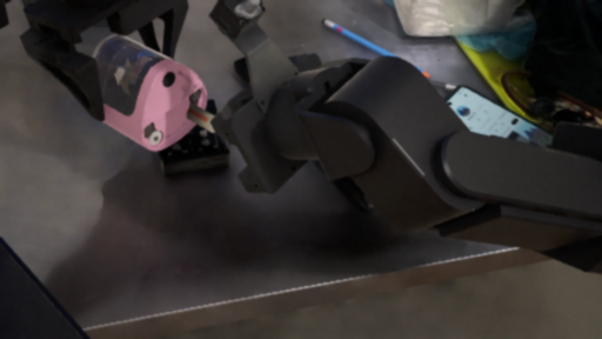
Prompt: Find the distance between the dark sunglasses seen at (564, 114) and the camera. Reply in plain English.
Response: The z-distance from the camera to the dark sunglasses seen at (564, 114) is 734 millimeters.

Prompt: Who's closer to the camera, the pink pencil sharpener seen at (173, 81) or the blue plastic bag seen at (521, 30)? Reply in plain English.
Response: Between the pink pencil sharpener seen at (173, 81) and the blue plastic bag seen at (521, 30), the lens is nearest to the pink pencil sharpener.

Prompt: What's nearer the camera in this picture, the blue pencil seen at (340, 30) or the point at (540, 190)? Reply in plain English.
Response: Of the blue pencil seen at (340, 30) and the point at (540, 190), nearest the camera position is the point at (540, 190).

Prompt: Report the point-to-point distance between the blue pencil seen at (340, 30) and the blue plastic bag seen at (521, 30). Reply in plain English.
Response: A straight line from the blue pencil seen at (340, 30) to the blue plastic bag seen at (521, 30) would be 235 millimeters long.

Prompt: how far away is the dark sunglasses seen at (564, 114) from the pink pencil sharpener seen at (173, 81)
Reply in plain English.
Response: The Euclidean distance from the pink pencil sharpener seen at (173, 81) to the dark sunglasses seen at (564, 114) measures 449 millimeters.

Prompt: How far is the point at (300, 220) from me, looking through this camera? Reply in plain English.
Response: From the viewpoint of this photo, the point at (300, 220) is 634 millimeters away.

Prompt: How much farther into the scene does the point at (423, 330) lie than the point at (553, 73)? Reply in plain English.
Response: The depth gap between the point at (553, 73) and the farther point at (423, 330) is 579 millimeters.

